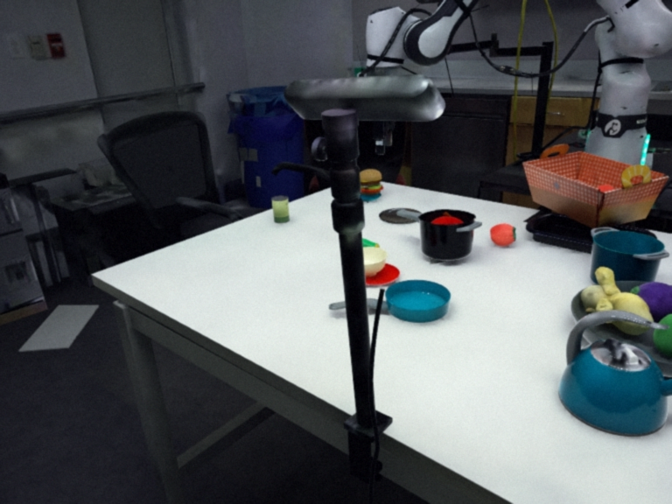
what is distance of the blue kettle located at (646, 415) to the camera
Report lengths in centimetres. Number only.
=> 60.6
From the camera's viewpoint, is the black pot located at (445, 241) closer in than the small green can located at (282, 207)? (Y/N)
=> Y
How much farther into the scene does the black office chair located at (170, 178) lie than the point at (171, 267) (centimetres)? Number only.
=> 120.4
From the camera, how far is the point at (494, 503) (centimetres)? Number only.
=> 55.4
